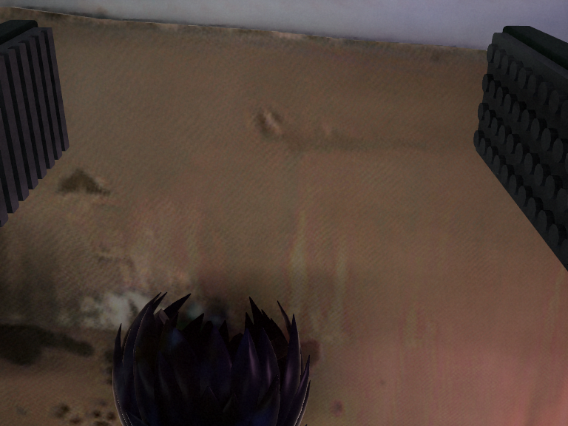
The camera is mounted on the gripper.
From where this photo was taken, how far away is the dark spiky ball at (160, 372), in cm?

16.4

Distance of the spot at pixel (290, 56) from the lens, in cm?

19.7

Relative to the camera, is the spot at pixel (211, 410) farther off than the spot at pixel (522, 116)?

Yep.

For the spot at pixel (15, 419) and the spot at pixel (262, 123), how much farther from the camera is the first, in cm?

3.1

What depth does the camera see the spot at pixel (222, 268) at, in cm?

21.6

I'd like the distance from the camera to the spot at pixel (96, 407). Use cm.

23.2

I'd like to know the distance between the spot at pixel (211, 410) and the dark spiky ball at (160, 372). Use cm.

1.6

